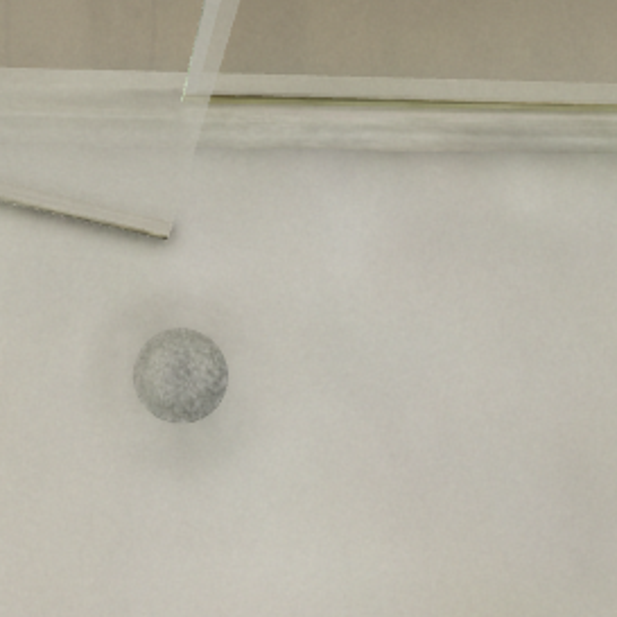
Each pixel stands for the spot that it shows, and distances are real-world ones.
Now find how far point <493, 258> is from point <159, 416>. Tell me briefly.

approx 470 mm

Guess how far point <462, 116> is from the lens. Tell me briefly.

Close to 1004 mm.

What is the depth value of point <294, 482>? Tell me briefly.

The depth is 862 mm.

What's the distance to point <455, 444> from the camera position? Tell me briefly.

Point <455, 444> sits about 926 mm away.

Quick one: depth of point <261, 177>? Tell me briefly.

The depth is 921 mm.

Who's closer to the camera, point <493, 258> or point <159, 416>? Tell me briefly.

Point <159, 416> is nearer the lens.

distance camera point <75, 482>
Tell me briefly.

Close to 791 mm.

